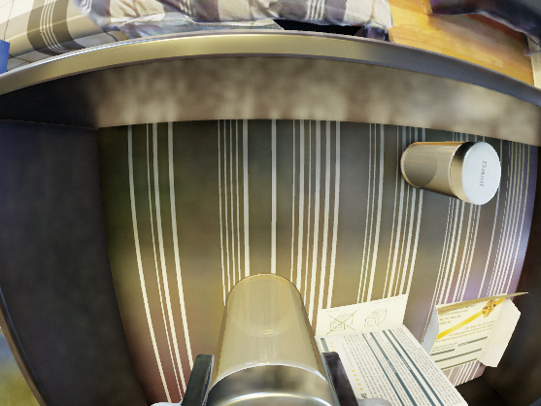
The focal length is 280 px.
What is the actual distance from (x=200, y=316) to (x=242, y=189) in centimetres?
13.3

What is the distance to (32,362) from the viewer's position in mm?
112

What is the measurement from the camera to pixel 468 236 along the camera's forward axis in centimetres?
26.8

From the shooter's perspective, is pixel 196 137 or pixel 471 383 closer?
pixel 196 137

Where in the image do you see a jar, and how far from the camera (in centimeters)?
[280, 328], 9.7 centimeters

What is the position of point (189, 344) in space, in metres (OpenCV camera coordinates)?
(-0.084, 0.150, 0.265)

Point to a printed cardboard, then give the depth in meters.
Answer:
[390, 316], 0.275 meters

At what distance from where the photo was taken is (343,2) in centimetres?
56.7

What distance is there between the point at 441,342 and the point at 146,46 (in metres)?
0.412

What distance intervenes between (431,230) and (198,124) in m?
0.250

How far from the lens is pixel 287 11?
57.5 cm

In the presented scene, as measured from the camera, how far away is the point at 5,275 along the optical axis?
0.105 m

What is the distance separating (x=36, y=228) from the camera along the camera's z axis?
0.137m

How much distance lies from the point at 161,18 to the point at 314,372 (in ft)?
2.422

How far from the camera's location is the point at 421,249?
0.867ft

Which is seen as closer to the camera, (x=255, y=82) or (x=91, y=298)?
(x=255, y=82)

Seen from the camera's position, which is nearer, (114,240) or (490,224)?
(114,240)

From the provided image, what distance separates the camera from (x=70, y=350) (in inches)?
6.16

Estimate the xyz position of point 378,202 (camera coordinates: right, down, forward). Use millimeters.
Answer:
(101, 0, 251)
